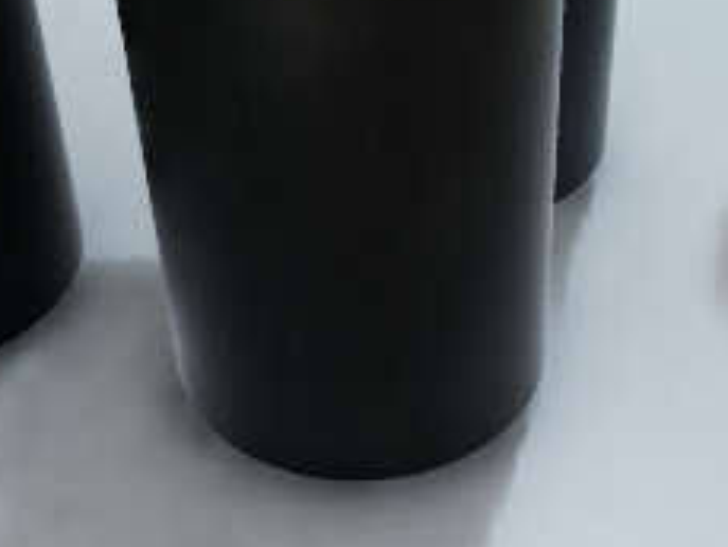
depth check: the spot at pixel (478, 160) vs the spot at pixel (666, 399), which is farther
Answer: the spot at pixel (666, 399)
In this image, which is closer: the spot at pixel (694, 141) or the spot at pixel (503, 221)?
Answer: the spot at pixel (503, 221)
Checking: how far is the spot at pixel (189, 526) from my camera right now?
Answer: 0.277 meters
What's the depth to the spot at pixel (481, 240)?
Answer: 0.254 meters
